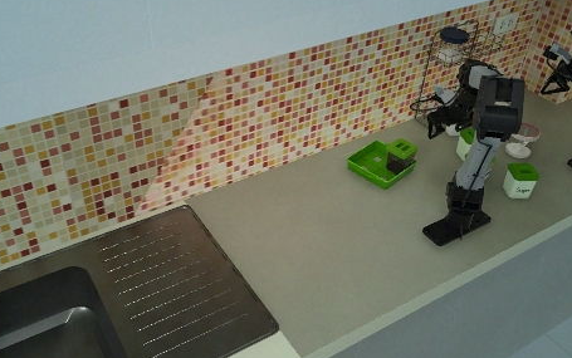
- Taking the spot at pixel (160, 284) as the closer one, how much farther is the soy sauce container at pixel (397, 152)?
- 1.2 ft.
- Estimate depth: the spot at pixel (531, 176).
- 5.4 ft.
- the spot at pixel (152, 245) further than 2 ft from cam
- Yes.
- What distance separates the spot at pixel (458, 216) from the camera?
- 5.0 ft.
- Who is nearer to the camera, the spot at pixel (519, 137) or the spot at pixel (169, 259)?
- The spot at pixel (169, 259).
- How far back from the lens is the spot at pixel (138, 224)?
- 4.9 ft.
